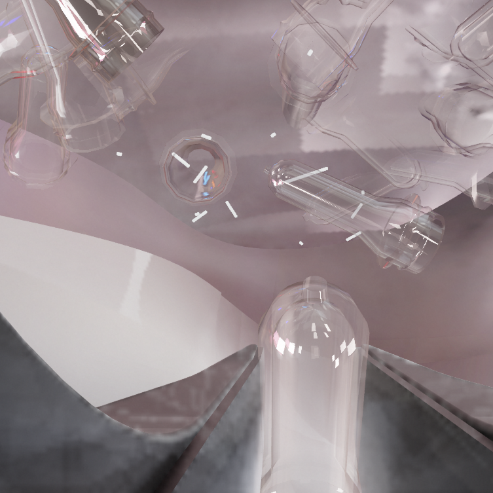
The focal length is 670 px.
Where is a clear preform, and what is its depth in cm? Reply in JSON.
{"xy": [98, 33], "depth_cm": 19.5}
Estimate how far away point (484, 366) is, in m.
0.29
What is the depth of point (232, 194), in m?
0.32
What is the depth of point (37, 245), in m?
0.21
